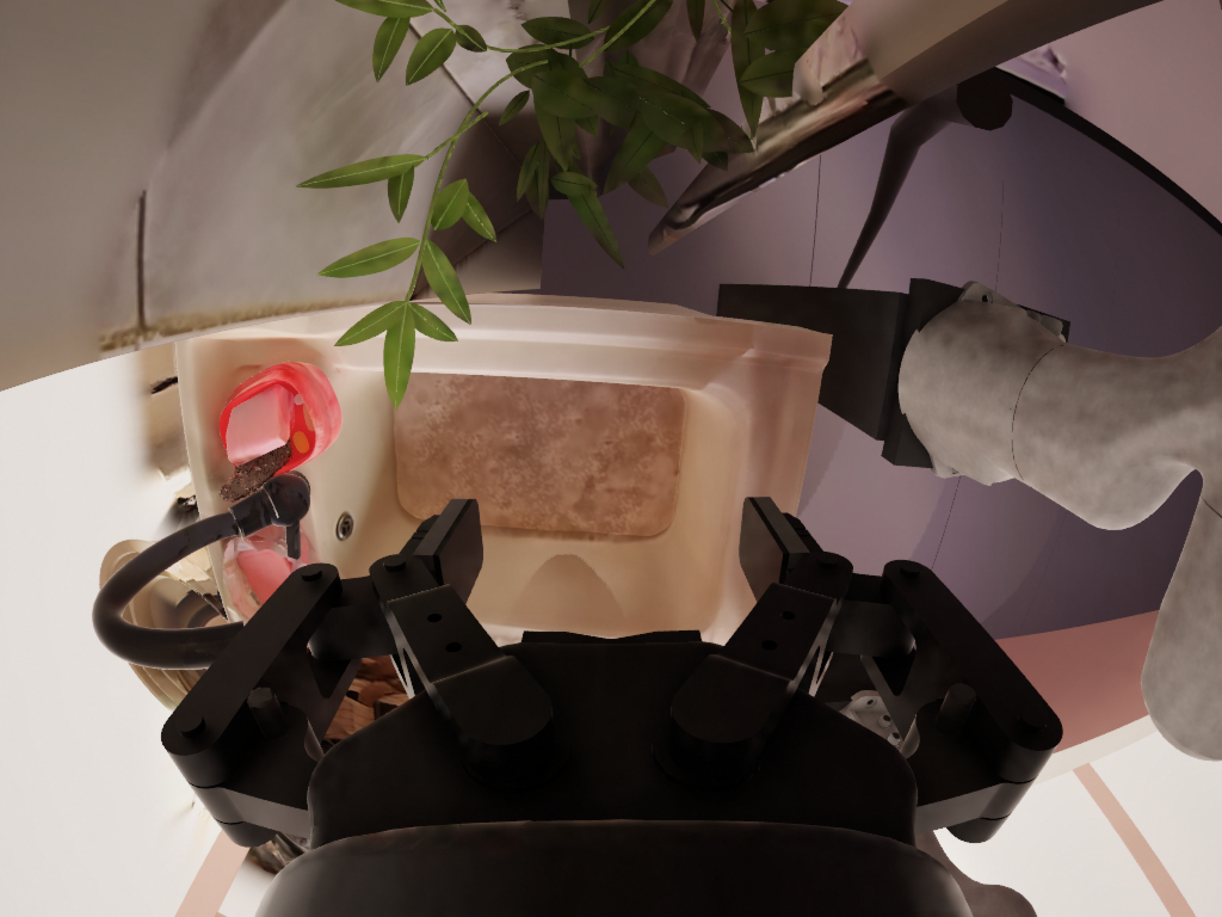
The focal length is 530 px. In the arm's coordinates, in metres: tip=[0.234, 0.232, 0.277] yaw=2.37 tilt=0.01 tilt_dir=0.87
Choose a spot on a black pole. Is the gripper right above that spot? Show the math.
Black pole: pixel (982, 108)
Going straight down, the gripper lands at: (610, 368)
Gap right in the image ~ 0.199 m
Gap up in the image ~ 0.183 m
Image right, in the arm's axes = (cos(yaw), sin(yaw)) = (cos(2.37), sin(2.37)) = (-0.717, 0.697)
Image up, in the arm's axes = (-sin(yaw), cos(yaw)) = (-0.697, -0.717)
Move = gap right * image right + gap up * image up = 0.199 * (-0.717, 0.697) + 0.183 * (-0.697, -0.717) = (-0.270, 0.007) m
New position = tip + move = (0.234, 0.232) + (-0.270, 0.007) = (-0.036, 0.239) m
Length of the move = sqrt((-0.270)**2 + 0.007**2) = 0.270 m
Lined up (within 0.02 m)? 0.270 >= 0.02, so no
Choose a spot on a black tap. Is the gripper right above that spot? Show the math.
Black tap: pixel (261, 505)
Going straight down, the gripper lands at: (610, 368)
Gap right in the image ~ -0.308 m
Gap up in the image ~ -0.096 m
Image right, in the arm's axes = (cos(yaw), sin(yaw)) = (cos(2.37), sin(2.37)) = (-0.717, 0.697)
Image up, in the arm's axes = (-sin(yaw), cos(yaw)) = (-0.697, -0.717)
Move = gap right * image right + gap up * image up = -0.308 * (-0.717, 0.697) + (-0.096) * (-0.697, -0.717) = (0.288, -0.146) m
New position = tip + move = (0.234, 0.232) + (0.288, -0.146) = (0.522, 0.086) m
Length of the move = sqrt(0.288**2 + (-0.146)**2) = 0.323 m
Lined up (within 0.02 m)? 0.323 >= 0.02, so no
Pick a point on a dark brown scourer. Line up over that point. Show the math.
Dark brown scourer: pixel (252, 471)
Going straight down, the gripper lands at: (610, 368)
Gap right in the image ~ -0.315 m
Gap up in the image ~ -0.065 m
Image right, in the arm's axes = (cos(yaw), sin(yaw)) = (cos(2.37), sin(2.37)) = (-0.717, 0.697)
Image up, in the arm's axes = (-sin(yaw), cos(yaw)) = (-0.697, -0.717)
Move = gap right * image right + gap up * image up = -0.315 * (-0.717, 0.697) + (-0.065) * (-0.697, -0.717) = (0.271, -0.173) m
New position = tip + move = (0.234, 0.232) + (0.271, -0.173) = (0.505, 0.059) m
Length of the move = sqrt(0.271**2 + (-0.173)**2) = 0.322 m
Already lined up (within 0.02 m)? 0.322 >= 0.02, so no
